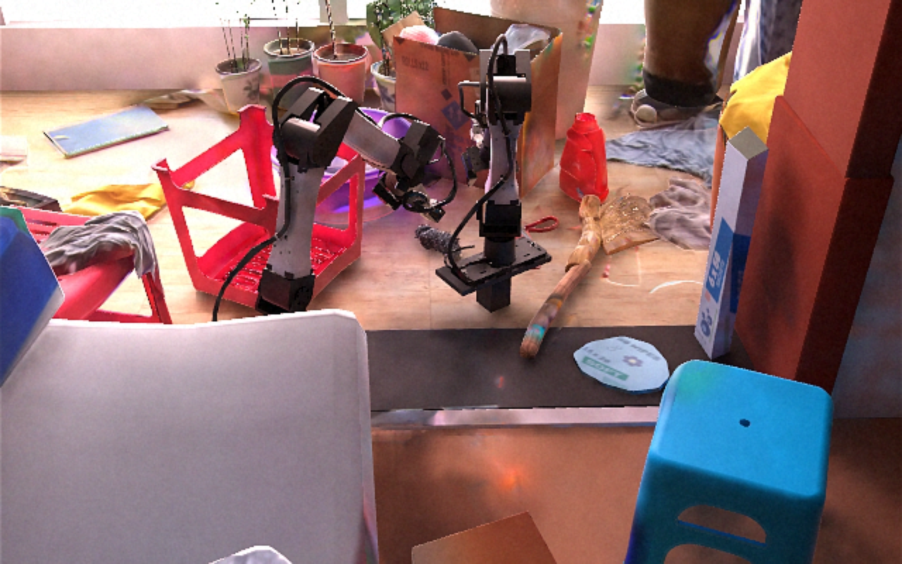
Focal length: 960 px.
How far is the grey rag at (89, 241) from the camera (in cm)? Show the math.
Real span ~ 17.5 cm
Edges: (50, 234), (156, 254)
Span in the image = sqrt((156 - 50)**2 + (254 - 234)**2) = 108 px
Distance = focal length * real span / span in the image = 960 * 17.5 / 108 = 155.6 cm
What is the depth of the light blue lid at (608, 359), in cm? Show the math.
Real span ~ 17.5 cm
Edges: (577, 351), (667, 376)
Span in the image = sqrt((667 - 577)**2 + (376 - 351)**2) = 93 px
Distance = focal length * real span / span in the image = 960 * 17.5 / 93 = 180.6 cm
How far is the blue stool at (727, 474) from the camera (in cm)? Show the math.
Real span ~ 23.5 cm
Edges: (647, 458), (825, 494)
Span in the image = sqrt((825 - 647)**2 + (494 - 458)**2) = 182 px
Distance = focal length * real span / span in the image = 960 * 23.5 / 182 = 124.0 cm
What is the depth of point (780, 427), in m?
1.375
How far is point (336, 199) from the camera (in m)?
2.216
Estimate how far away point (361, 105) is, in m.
2.829
